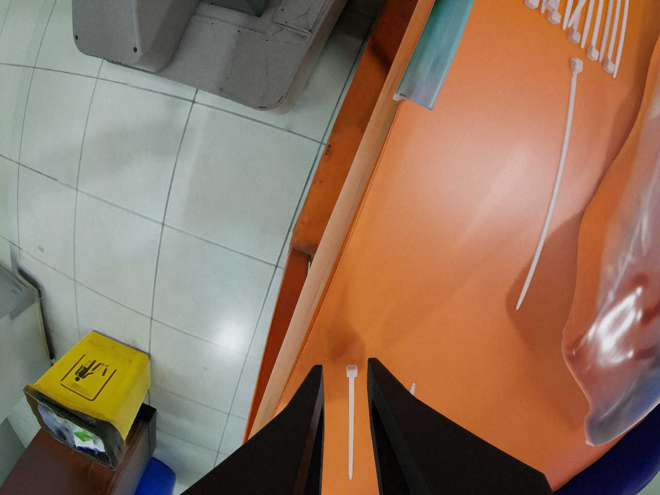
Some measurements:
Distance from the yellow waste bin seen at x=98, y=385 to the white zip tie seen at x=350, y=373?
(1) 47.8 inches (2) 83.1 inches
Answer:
1
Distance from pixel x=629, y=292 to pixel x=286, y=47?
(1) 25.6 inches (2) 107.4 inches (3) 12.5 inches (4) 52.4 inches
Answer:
1
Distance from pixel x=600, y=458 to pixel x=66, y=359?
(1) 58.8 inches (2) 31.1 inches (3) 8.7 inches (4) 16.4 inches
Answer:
1
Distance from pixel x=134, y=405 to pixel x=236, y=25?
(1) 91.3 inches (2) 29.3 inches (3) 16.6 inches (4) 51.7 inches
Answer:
4
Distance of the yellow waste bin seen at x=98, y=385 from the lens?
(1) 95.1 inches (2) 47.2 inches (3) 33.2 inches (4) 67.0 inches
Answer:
3
